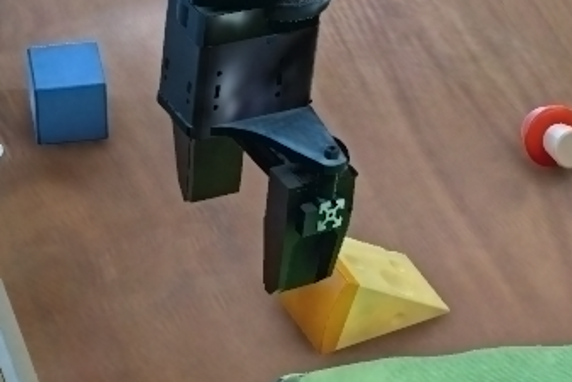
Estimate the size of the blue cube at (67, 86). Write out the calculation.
Actual span ≈ 4.0 cm
Opposite edges: (63, 44), (73, 142)
Span in pixels = √((73 - 63)² + (142 - 44)²) = 99 px
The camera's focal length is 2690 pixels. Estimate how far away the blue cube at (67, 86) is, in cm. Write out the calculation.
Distance from the camera = focal length × actual span / span in pixels = 2690 × 4.0 / 99 = 108.7 cm
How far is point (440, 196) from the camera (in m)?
1.082
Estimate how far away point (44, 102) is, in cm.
107.9
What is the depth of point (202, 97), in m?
0.888
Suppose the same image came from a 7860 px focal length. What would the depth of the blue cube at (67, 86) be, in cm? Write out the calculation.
Distance from the camera = focal length × actual span / span in pixels = 7860 × 4.0 / 99 = 317.6 cm
